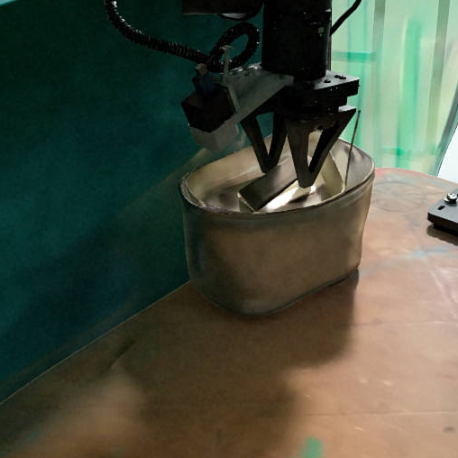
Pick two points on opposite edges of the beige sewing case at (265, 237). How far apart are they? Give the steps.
Actual span ≈ 17.4 cm
Opposite edges: (185, 251), (365, 220)
Span in the image = √((365 - 185)² + (251 - 220)²) = 183 px
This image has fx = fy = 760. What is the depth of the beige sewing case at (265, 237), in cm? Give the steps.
Distance from the camera = focal length × actual span / span in the image = 760 × 17.4 / 183 = 72.3 cm
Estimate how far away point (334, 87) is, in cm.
63.7
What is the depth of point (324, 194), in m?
0.742
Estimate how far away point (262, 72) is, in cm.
65.4
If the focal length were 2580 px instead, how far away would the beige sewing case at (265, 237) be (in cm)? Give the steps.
Distance from the camera = focal length × actual span / span in the image = 2580 × 17.4 / 183 = 245.3 cm
